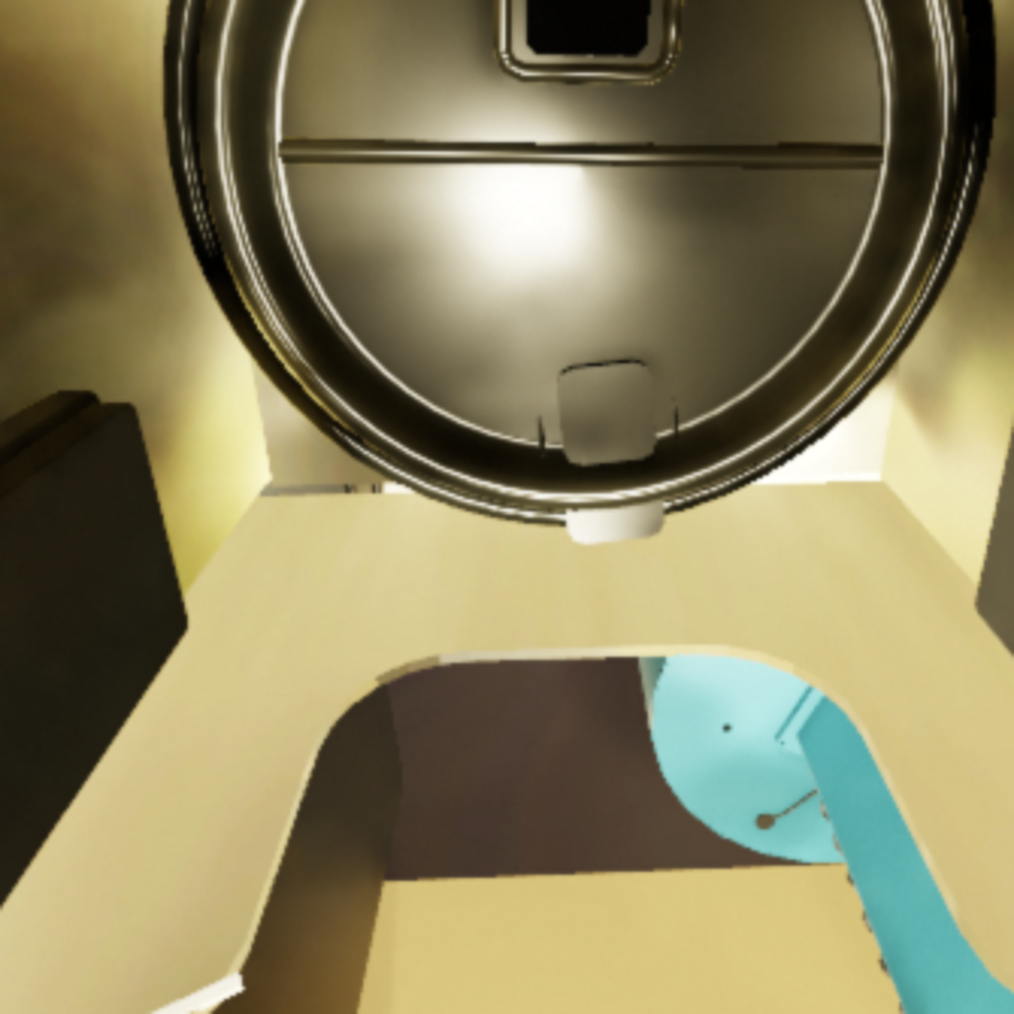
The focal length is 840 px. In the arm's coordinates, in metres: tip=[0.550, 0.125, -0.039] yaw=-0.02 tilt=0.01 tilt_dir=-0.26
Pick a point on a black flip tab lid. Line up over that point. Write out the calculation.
Black flip tab lid: pixel (697, 49)
Going straight down, the gripper lands at: (569, 405)
Offset right in the image ≈ 0.013 m
Offset up in the image ≈ 0.036 m
Image right, in the arm's axes = (cos(yaw), sin(yaw)) = (cos(-0.02), sin(-0.02)) = (1.000, -0.020)
Image up, in the arm's axes = (-sin(yaw), cos(yaw)) = (0.020, 1.000)
Move = offset right * image right + offset up * image up = 0.013 * (1.000, -0.020) + 0.036 * (0.020, 1.000) = (0.014, 0.036) m
New position = tip + move = (0.550, 0.125) + (0.014, 0.036) = (0.564, 0.161) m
Distance to move = sqrt(0.014^2 + 0.036^2) = 0.039 m
Lined up already (within 0.02 m)? 0.039 >= 0.02, so no
